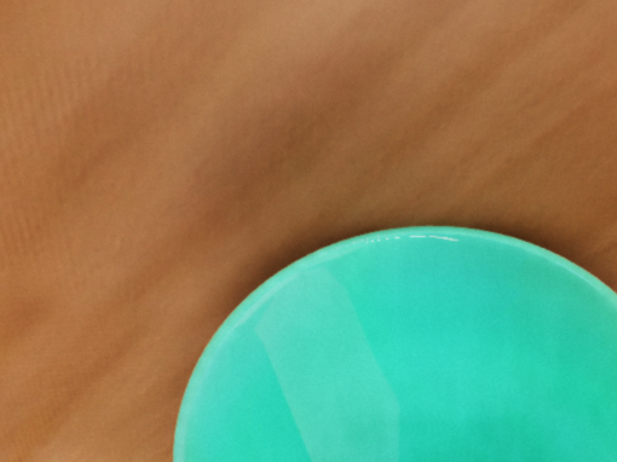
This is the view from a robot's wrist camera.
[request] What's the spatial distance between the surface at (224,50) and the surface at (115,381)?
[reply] 58 mm
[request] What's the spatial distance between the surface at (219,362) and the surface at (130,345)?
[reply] 29 mm
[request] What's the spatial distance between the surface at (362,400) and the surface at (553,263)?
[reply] 36 mm
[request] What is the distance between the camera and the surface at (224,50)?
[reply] 92 mm
